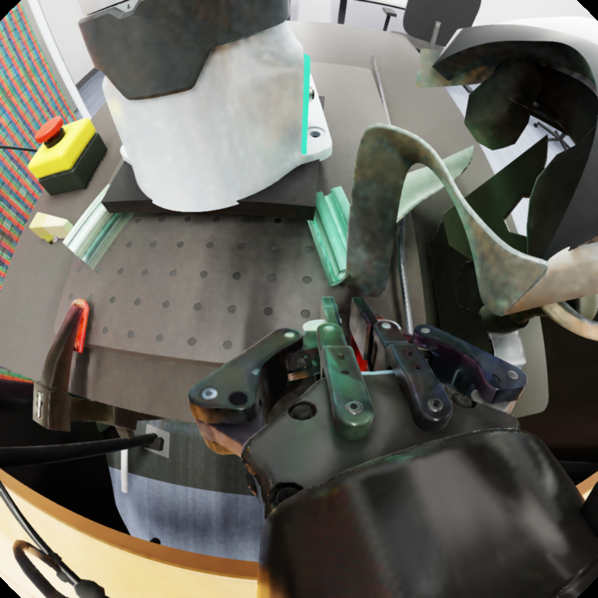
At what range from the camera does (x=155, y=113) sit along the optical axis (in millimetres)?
112

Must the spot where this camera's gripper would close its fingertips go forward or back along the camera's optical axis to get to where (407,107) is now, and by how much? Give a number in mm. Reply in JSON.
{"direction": "forward", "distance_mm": 147}

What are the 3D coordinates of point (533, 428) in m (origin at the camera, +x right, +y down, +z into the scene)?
(0.630, 0.349, 0.512)

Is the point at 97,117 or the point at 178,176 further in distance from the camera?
the point at 97,117

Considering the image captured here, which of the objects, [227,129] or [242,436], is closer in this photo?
[242,436]

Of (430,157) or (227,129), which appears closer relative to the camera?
(430,157)

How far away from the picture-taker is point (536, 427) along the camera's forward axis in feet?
1.648

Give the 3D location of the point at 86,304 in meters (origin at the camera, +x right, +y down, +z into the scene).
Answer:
(-0.169, 0.004, 0.179)

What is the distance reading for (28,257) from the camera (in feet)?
0.717

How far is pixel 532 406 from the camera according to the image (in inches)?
7.11

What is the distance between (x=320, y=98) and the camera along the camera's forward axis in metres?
0.228

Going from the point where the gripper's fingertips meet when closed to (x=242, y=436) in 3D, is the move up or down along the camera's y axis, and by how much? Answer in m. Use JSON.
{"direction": "down", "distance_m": 0.034}

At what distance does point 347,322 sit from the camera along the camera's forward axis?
0.629 feet

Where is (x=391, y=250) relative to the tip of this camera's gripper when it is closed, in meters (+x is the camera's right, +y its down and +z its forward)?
(0.014, -0.029, -0.058)

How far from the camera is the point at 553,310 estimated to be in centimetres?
12.5

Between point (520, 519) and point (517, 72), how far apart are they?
0.169 metres

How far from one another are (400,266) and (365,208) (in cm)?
8.6

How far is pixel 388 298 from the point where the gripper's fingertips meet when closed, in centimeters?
4.8

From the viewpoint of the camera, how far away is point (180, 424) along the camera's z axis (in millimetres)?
919

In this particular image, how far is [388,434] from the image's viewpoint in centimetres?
7.2

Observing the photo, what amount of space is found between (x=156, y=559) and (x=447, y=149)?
1.660 ft

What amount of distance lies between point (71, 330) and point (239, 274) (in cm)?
14.1

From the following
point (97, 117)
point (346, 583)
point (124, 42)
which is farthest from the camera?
point (97, 117)

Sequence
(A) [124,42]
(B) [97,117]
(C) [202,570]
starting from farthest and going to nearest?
(B) [97,117], (C) [202,570], (A) [124,42]

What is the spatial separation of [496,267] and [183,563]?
0.825 feet

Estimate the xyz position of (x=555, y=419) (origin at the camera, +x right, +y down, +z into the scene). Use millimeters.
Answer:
(633, 297, 441)

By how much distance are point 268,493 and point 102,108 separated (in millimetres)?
573
